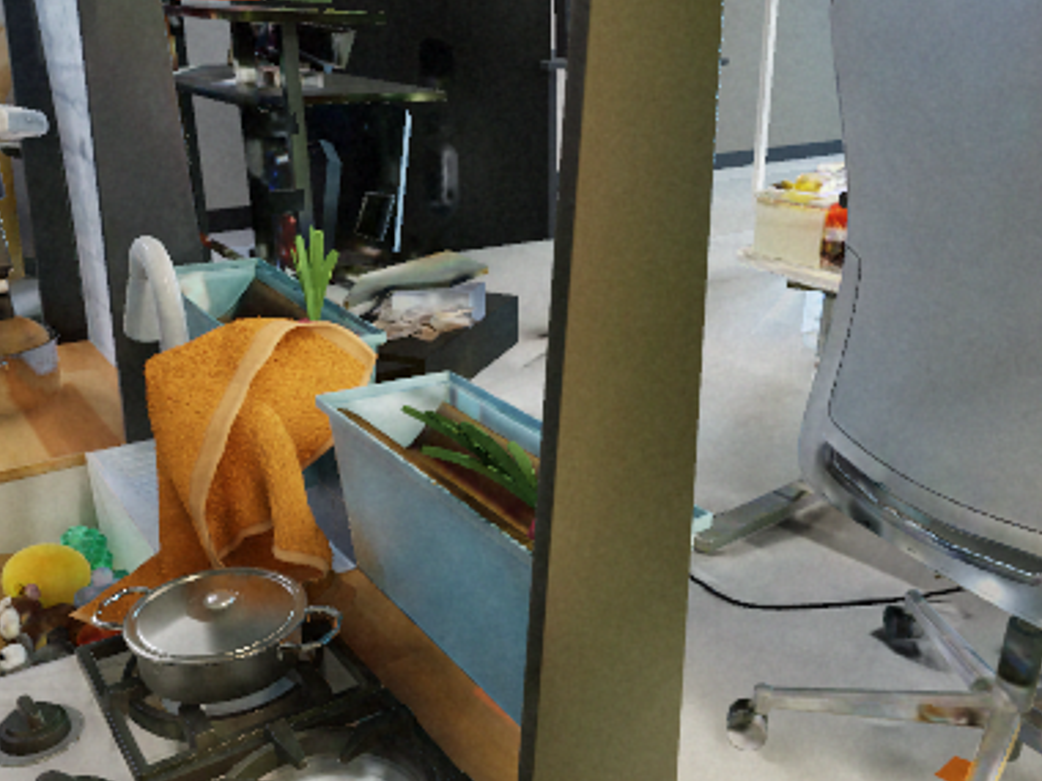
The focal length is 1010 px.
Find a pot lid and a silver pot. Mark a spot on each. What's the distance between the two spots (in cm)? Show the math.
Pot lid: pixel (217, 620), depth ~ 56.4 cm
Silver pot: pixel (212, 678), depth ~ 54.6 cm
Offset in the image plane ~ 2.8 cm
Depth offset = 56.4 - 54.6 = 1.8 cm
Distance = sqrt(offset in the image plane**2 + depth offset**2) = sqrt(2.8**2 + 1.8**2) = 3.3 cm
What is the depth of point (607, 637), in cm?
42.9
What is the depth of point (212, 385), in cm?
66.4
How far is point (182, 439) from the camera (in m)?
0.652
